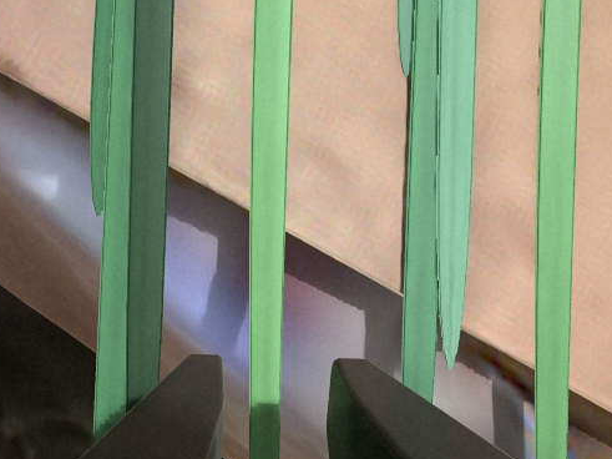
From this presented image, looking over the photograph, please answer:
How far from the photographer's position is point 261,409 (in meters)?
0.129

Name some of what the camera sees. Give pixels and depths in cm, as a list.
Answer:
- green onion stalk (130, 281): 12.6 cm
- green leaf (268, 246): 12.9 cm

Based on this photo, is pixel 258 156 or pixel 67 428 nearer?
pixel 258 156

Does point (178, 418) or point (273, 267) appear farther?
point (273, 267)

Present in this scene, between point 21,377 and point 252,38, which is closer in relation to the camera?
point 252,38

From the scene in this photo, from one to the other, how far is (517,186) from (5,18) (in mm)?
79

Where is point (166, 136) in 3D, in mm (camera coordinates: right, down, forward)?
(-20, -13, 126)

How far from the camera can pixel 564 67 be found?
13.3 cm

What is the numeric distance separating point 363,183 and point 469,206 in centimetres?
1.5

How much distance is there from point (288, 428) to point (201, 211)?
0.044m

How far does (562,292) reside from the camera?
134mm

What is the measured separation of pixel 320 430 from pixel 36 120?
0.069m

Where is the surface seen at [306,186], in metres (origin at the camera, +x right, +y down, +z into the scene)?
(0.000, -0.006, 0.130)

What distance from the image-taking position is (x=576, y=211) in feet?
0.441

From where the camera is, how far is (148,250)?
12.6 centimetres

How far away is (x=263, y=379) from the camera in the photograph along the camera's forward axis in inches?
5.10

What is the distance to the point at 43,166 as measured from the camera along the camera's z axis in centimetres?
14.6

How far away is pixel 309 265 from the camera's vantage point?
141mm
